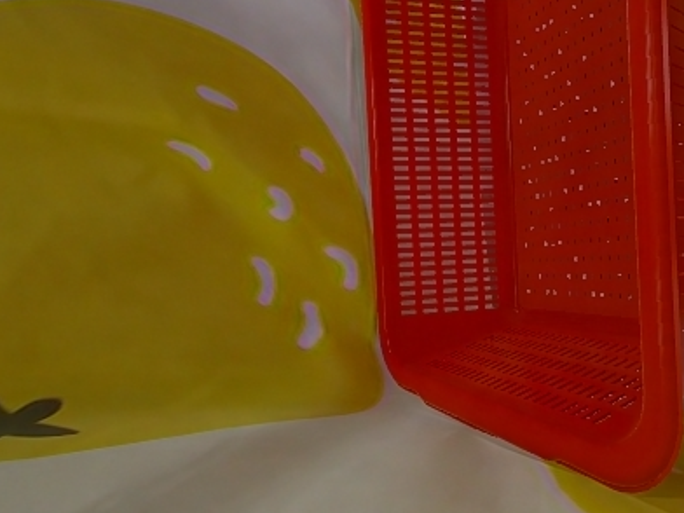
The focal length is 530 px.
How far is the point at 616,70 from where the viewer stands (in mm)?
299

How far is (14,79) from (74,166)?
0.199 ft

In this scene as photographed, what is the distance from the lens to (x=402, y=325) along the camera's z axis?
0.400 meters

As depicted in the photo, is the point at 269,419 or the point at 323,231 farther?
the point at 323,231

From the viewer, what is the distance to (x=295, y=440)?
0.255 meters

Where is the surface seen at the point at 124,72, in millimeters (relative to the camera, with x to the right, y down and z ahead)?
(-137, -120, 383)

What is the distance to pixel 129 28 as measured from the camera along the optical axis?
390 mm

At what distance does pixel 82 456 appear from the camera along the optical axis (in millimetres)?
236

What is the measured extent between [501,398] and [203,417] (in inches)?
6.27

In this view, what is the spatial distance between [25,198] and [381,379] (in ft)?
0.827

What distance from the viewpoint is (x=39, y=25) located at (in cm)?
37.1

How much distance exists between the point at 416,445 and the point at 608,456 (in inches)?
3.68

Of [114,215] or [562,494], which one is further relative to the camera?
[114,215]

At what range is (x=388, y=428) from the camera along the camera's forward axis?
28.5 cm

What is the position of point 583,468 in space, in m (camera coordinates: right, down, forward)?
(0.099, 0.087, 0.197)

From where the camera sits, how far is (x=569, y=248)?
0.341 metres

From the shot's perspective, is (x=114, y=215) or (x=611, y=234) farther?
(x=114, y=215)
